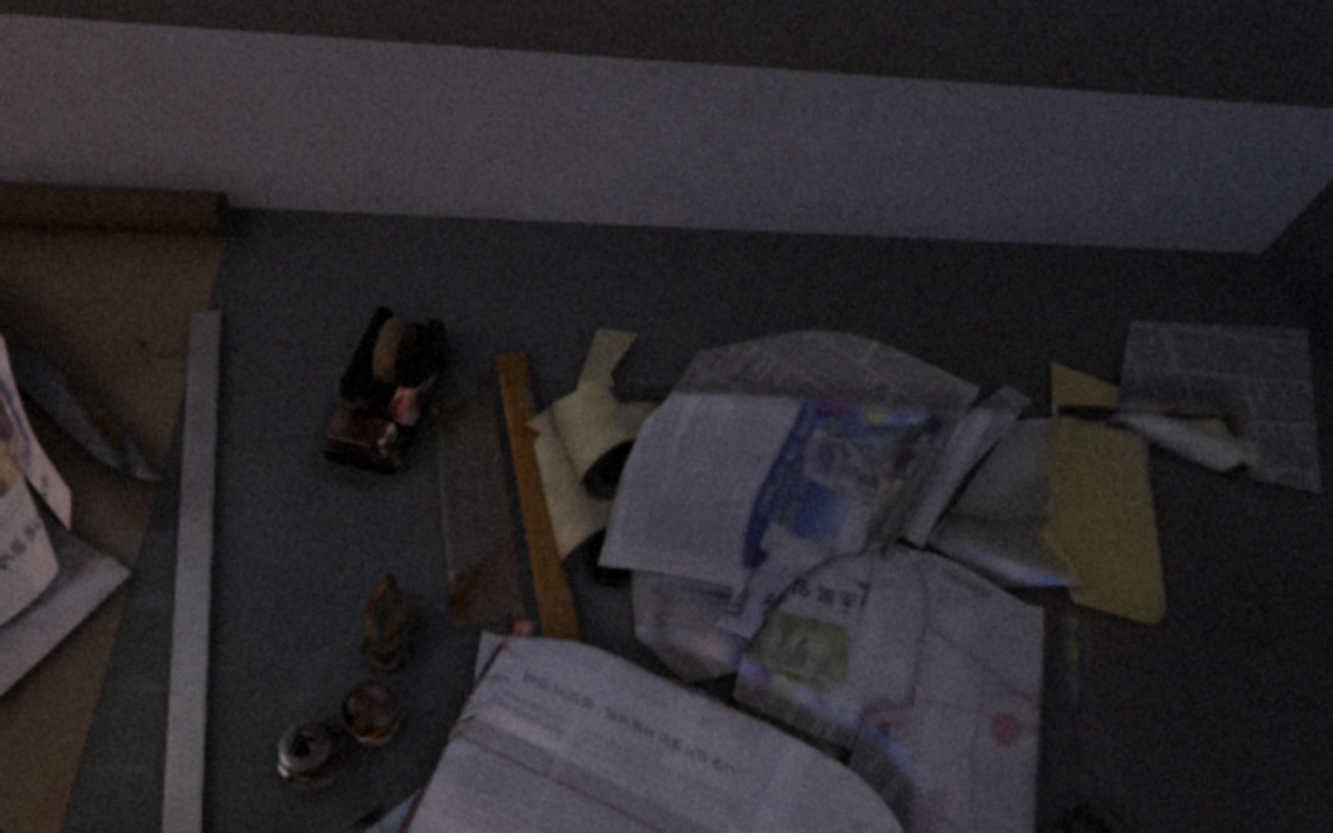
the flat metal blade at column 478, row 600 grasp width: 5.5 centimeters
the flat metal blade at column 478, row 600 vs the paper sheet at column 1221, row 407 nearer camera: the flat metal blade
